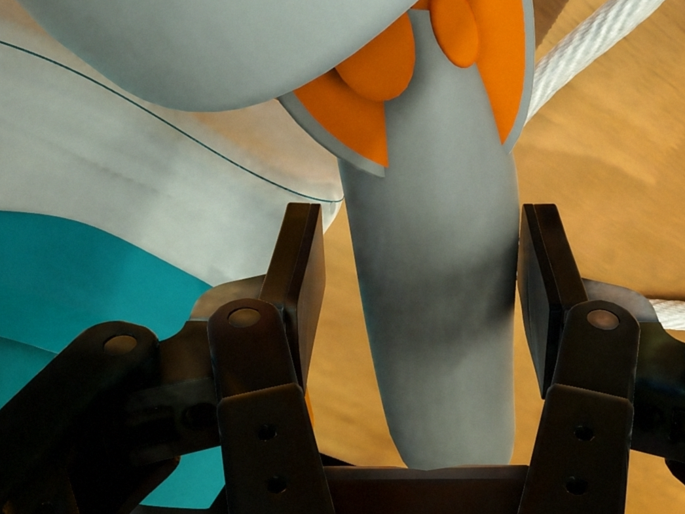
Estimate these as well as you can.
Give me the side offset to the white rope seen at x=641, y=2, measured from the fingertips. Answer in centimeters. -> Best guess: 8.7 cm to the right.
Robot, how far up or down in your own frame do you need to shift to line up with the white rope seen at x=641, y=2, in centimeters? -> Just 0.6 cm up.
What is the remaining forward travel for the fingers to reach the white rope seen at x=641, y=2, in centimeters? -> Something like 16.4 cm.
